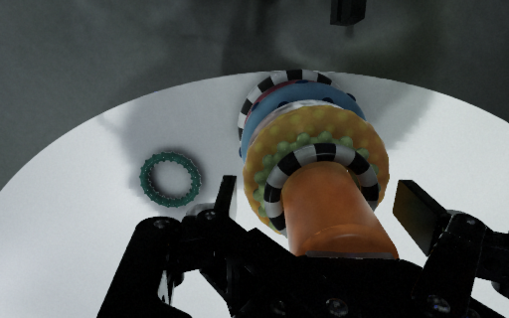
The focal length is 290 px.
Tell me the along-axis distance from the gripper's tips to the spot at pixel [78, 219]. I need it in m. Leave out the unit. 0.118
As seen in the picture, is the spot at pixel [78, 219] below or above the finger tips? below
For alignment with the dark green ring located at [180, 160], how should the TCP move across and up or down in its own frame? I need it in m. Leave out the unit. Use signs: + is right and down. (-0.109, 0.028)
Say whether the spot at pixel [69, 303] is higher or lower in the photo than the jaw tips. lower
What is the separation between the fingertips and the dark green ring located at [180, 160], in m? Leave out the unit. 0.155
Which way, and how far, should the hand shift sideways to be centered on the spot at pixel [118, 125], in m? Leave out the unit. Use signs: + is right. -0.169
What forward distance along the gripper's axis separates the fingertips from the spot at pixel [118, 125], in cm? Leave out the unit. 11.7
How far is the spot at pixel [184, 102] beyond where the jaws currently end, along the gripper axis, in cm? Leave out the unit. 11.8
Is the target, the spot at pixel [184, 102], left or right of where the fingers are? left
